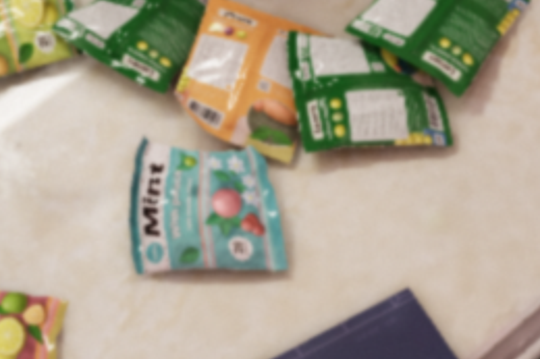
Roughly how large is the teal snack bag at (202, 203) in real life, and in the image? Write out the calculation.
Physical size ≈ 14.2 cm
Edges: (130, 204), (275, 202)
Apparent size = √((275 - 130)² + (204 - 202)²) = 145 px
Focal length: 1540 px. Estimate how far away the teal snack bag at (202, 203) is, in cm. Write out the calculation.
Depth = focal length · physical size / apparent size = 1540 · 14.2 / 145 = 150.8 cm
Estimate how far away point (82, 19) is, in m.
1.585
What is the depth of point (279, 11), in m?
1.631
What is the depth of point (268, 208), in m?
1.505
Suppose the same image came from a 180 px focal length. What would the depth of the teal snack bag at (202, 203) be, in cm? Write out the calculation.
Depth = focal length · physical size / apparent size = 180 · 14.2 / 145 = 17.6 cm
